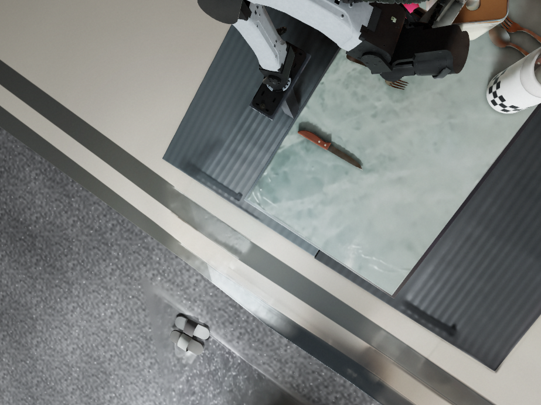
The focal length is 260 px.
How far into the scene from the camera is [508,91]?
58.5 centimetres

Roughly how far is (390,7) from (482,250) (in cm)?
97.8

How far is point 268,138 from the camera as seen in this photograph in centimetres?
110.2

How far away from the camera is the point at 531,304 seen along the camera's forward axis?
94.2cm

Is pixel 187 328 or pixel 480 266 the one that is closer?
pixel 480 266

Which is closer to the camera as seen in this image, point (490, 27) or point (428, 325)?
point (490, 27)

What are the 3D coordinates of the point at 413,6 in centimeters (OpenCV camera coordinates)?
(34.0, -46.7, 61.1)

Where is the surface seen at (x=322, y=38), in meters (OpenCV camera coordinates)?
(0.207, -0.653, 1.034)

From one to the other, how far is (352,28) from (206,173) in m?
0.903

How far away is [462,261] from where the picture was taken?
979 millimetres

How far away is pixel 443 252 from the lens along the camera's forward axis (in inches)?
38.99

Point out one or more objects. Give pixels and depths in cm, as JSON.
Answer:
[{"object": "tissue box", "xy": [479, 31], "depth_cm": 51.0}, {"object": "metal spoon", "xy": [504, 40], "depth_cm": 64.6}, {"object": "brown handled knife", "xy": [316, 140], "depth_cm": 74.5}, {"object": "white cutlery container", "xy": [513, 94], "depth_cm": 57.6}]

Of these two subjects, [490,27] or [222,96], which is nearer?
[490,27]

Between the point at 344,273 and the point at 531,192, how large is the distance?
74.0 cm

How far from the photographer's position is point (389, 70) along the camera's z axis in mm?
425

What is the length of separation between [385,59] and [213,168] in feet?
2.863

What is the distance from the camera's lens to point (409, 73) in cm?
43.1

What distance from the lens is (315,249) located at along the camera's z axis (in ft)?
3.562
